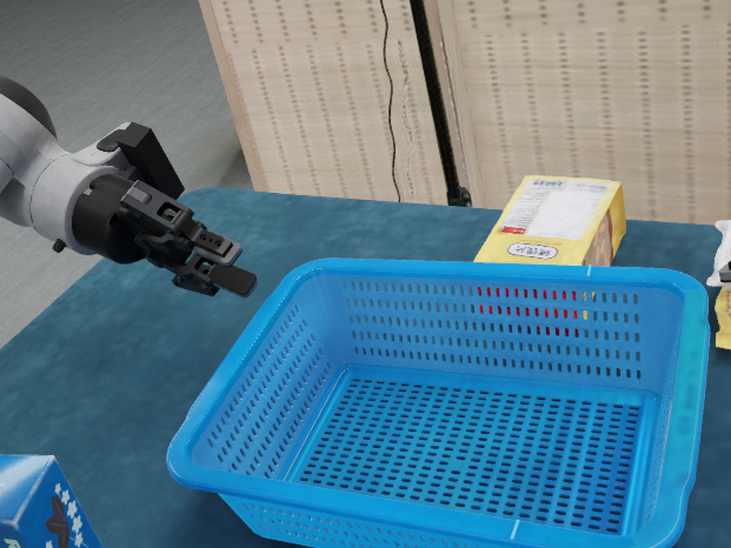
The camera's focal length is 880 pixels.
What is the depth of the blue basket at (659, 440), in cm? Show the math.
Actual size ~ 35.0 cm
Edges: (227, 354), (699, 450)
Size in the image = sqrt((699 - 227)**2 + (450 - 354)**2) = 482 px
Depth = focal length * actual size / size in the image = 880 * 35.0 / 482 = 63.9 cm
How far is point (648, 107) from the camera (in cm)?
145.2
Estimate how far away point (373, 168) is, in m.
1.840
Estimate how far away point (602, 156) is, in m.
1.547
